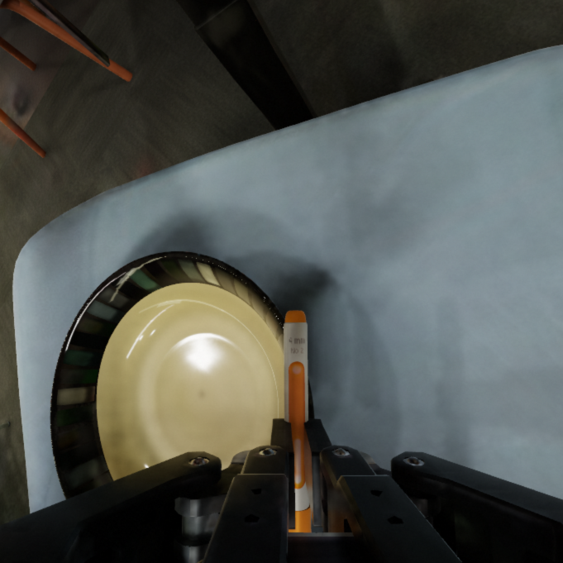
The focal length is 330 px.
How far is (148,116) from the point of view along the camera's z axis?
1.242m

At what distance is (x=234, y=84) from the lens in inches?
42.74

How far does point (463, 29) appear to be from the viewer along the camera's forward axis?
0.806m

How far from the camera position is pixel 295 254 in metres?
0.237

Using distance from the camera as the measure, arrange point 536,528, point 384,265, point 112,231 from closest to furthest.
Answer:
point 536,528
point 384,265
point 112,231

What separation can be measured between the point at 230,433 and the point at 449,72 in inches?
37.38

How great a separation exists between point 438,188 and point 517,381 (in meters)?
0.114

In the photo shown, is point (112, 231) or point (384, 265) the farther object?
point (112, 231)

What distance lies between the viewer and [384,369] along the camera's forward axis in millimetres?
202

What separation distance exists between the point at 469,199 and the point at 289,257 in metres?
0.116

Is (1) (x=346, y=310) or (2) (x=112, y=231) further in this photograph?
(2) (x=112, y=231)

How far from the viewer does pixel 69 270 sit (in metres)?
0.298

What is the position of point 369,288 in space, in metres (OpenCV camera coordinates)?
(0.056, 0.004, 0.211)

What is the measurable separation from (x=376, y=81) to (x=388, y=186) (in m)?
0.835

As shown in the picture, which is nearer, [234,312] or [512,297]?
[512,297]

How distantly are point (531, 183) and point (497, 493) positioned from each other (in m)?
0.161

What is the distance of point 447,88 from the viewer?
213 millimetres

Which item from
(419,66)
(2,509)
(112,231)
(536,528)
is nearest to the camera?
(536,528)

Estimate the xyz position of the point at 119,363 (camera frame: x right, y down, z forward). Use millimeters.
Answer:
(-131, 66, 263)

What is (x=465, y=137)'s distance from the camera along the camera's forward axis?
195 mm

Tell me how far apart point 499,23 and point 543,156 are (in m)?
0.890

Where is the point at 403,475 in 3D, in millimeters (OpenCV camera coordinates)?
(31, 49, 83)

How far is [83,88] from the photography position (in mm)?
1450
